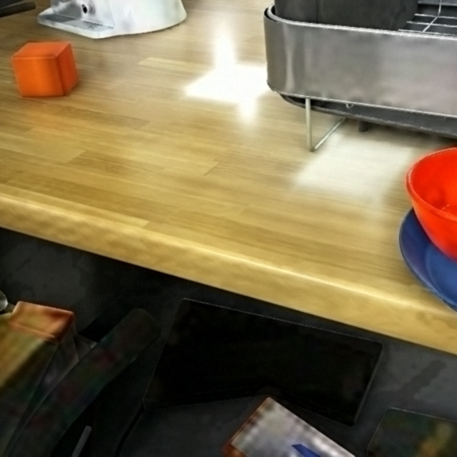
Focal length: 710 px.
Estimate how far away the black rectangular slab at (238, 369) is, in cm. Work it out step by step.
Real size ≈ 37.6 cm
Edge pixels: (161, 352), (364, 398)
Apparent size = sqrt((364 - 161)^2 + (398 - 352)^2) = 208 px
Depth = focal length * real size / apparent size = 710 * 37.6 / 208 = 128.3 cm
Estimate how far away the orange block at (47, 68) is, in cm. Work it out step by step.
Real size ≈ 7.0 cm
Edge pixels: (14, 70), (75, 68)
Apparent size = sqrt((75 - 14)^2 + (70 - 68)^2) = 61 px
Depth = focal length * real size / apparent size = 710 * 7.0 / 61 = 81.5 cm
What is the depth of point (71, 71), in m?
0.814
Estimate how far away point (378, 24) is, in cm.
72.4
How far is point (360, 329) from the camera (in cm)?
135.1
